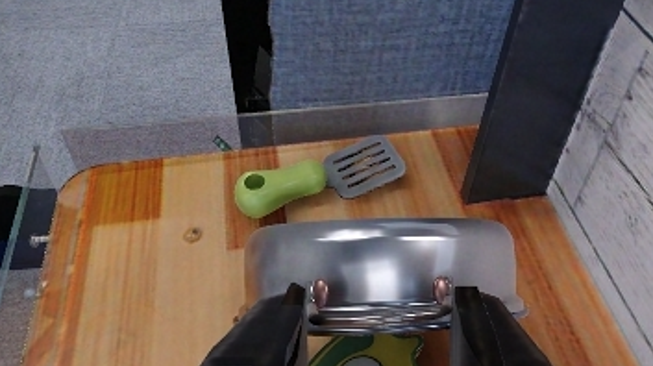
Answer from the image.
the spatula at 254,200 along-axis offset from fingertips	5.2 in.
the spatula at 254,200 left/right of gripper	Left.
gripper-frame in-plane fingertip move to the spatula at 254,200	Left by 2.5 in; down by 0.6 in.
